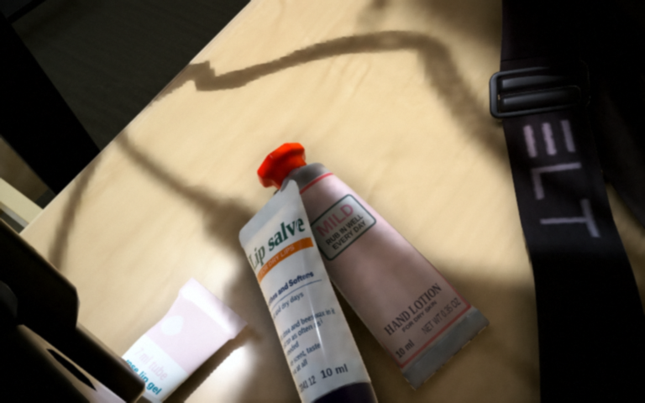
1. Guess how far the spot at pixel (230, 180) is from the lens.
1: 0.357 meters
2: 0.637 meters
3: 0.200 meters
3
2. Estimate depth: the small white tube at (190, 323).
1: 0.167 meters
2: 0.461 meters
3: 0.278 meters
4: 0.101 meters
1
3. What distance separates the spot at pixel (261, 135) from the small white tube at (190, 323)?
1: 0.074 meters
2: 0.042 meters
1
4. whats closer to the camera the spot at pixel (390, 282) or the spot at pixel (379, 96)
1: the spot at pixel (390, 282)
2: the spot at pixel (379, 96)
1
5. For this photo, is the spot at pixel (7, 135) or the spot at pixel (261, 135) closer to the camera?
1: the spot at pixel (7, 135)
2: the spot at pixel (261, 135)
2
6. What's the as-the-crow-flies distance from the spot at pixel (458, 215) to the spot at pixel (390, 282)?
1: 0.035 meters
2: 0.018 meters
1
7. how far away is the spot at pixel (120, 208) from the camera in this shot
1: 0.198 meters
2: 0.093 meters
1
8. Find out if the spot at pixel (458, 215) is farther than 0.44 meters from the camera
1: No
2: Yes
1
